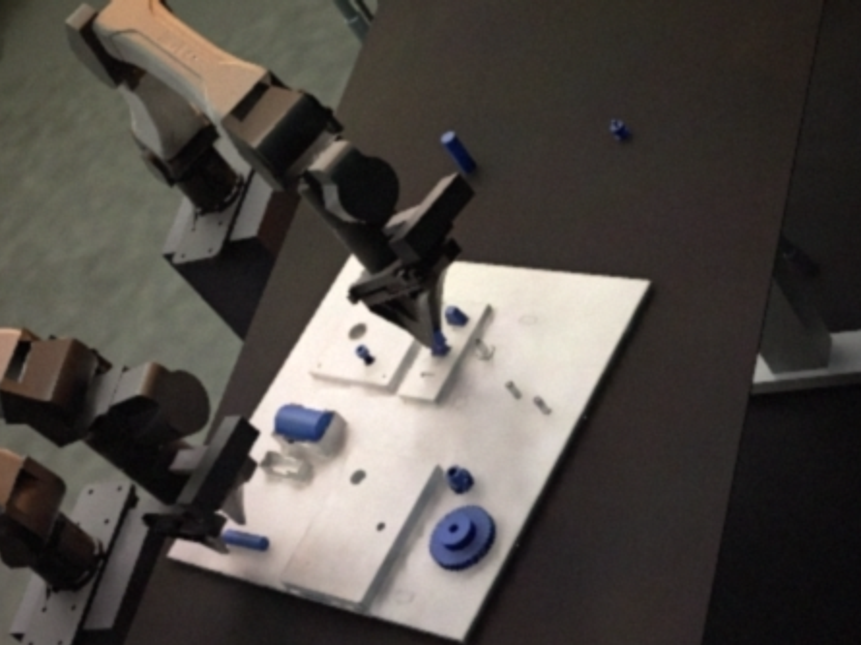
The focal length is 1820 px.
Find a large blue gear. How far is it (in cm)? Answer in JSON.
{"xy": [475, 529], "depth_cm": 157.8}
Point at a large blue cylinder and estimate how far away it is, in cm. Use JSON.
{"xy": [306, 419], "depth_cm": 175.0}
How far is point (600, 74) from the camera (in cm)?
190.8
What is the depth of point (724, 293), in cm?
162.7
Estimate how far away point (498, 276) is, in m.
1.79
